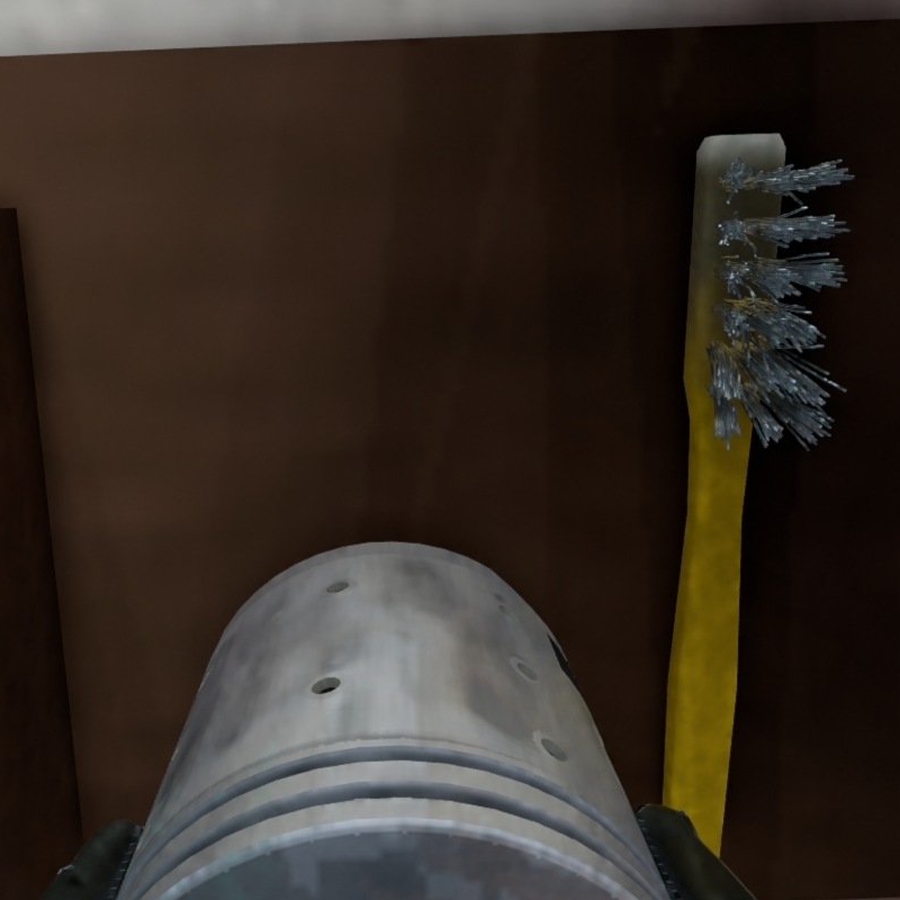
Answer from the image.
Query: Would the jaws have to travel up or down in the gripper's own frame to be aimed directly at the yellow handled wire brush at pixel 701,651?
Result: Down
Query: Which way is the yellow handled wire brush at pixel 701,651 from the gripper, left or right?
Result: Right
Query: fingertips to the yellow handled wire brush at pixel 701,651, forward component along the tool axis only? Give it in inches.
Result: 2.0 inches
